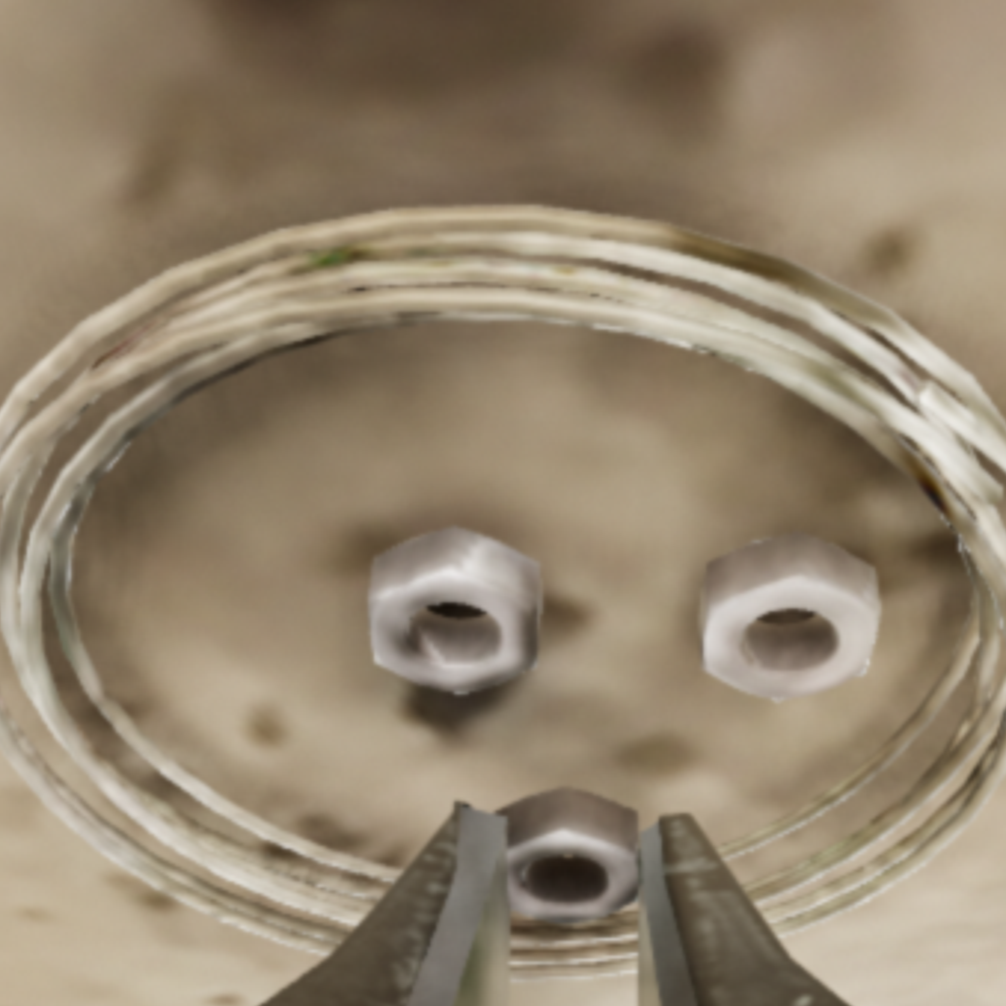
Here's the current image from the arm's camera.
the hex nut seen at <476, 663> width across: 1.3 cm.
